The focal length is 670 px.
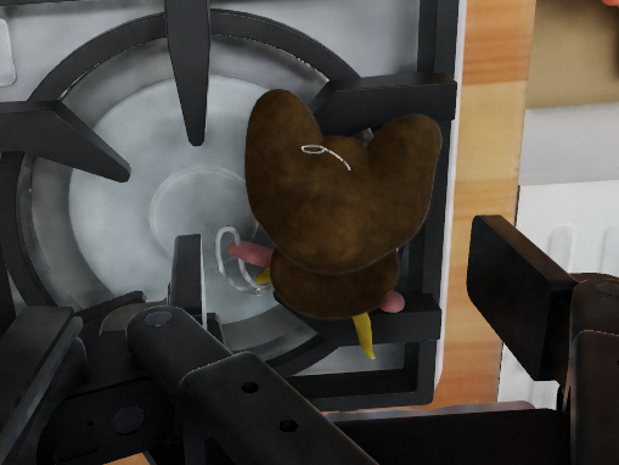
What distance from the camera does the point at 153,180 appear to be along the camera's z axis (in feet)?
0.598

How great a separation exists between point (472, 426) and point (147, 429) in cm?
5.3

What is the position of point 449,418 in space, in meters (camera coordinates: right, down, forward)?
(0.019, 0.025, 0.096)

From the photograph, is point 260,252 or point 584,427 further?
point 260,252

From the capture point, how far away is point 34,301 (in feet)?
0.614

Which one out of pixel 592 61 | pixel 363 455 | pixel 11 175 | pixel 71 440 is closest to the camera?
pixel 363 455

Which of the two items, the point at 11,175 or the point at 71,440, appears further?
the point at 11,175

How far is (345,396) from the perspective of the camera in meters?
0.217

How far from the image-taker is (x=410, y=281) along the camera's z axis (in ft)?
0.698

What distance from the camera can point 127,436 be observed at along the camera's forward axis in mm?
112

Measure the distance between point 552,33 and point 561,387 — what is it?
0.686ft

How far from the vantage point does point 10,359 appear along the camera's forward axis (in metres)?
0.097

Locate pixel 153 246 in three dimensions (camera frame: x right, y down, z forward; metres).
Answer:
(-0.045, 0.004, 0.191)

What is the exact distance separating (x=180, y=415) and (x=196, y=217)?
94 millimetres

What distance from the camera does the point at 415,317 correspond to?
0.647 ft

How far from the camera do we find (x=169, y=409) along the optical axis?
0.114m

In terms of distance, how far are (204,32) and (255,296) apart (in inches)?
3.25

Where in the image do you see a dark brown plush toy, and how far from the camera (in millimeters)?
(352, 201), 148 millimeters
